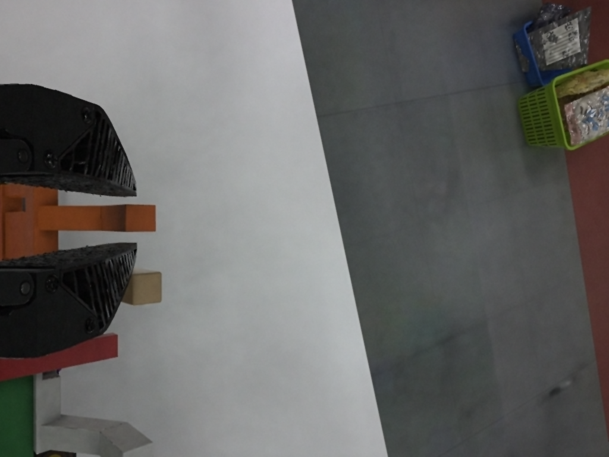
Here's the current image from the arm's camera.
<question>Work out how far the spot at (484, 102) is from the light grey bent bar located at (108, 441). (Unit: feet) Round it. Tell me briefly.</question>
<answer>Approximately 5 feet.</answer>
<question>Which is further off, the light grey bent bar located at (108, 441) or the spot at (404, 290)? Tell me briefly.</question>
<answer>Looks like the spot at (404, 290).</answer>
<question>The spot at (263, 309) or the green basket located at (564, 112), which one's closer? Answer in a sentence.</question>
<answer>It's the spot at (263, 309).</answer>
